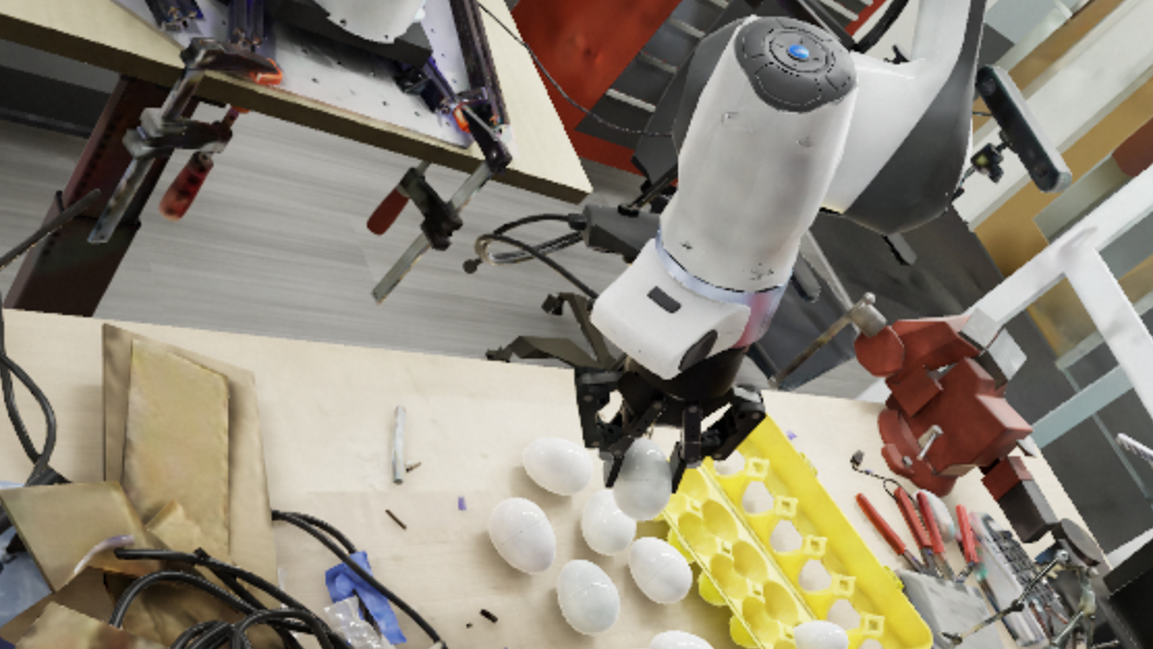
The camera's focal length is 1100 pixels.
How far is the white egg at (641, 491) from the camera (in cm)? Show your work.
Physical size: about 5.8 cm
Endpoints: (631, 518), (659, 445)
Size in the image = sqrt((659 - 631)^2 + (518 - 445)^2) = 78 px
Depth = focal length * physical size / size in the image = 1100 * 5.8 / 78 = 81.8 cm
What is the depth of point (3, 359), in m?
0.639
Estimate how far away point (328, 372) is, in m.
0.840
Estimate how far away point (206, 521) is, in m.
0.656
